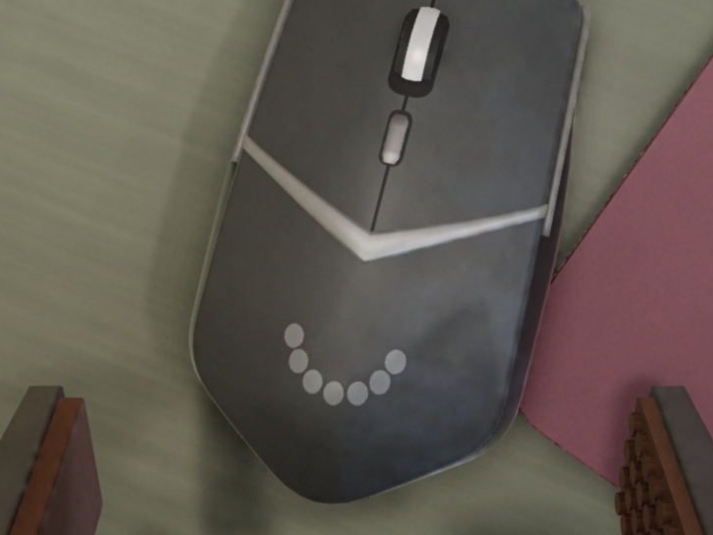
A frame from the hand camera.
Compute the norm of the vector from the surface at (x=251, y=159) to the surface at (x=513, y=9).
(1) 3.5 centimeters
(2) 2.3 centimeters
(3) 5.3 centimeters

3

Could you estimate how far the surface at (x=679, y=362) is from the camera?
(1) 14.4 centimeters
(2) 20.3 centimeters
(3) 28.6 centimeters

2

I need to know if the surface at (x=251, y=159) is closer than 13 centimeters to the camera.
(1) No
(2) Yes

1

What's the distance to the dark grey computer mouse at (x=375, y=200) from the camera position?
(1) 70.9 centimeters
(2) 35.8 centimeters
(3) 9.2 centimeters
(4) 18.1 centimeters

4

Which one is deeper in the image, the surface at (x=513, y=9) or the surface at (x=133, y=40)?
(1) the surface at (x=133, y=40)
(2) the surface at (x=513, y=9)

1

